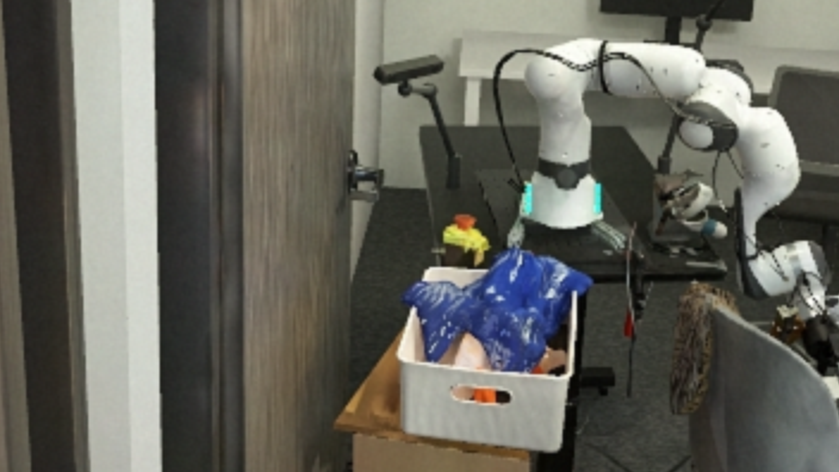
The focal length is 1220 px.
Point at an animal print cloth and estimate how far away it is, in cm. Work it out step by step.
Position in the image: (687, 365)
Opposite edges: (669, 398), (717, 288)
Size in the image = √((717 − 669)² + (398 − 288)²) = 120 px
True size ≈ 23.2 cm
Depth = focal length × true size / size in the image = 1220 × 23.2 / 120 = 235.9 cm
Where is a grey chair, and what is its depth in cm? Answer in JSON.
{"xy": [759, 439], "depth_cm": 224.0}
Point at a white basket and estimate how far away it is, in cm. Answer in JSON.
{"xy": [542, 401], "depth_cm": 199.8}
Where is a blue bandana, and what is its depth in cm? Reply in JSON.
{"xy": [508, 306], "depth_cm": 217.5}
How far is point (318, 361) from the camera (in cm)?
230.6
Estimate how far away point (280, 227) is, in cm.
188.0
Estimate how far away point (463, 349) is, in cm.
213.4
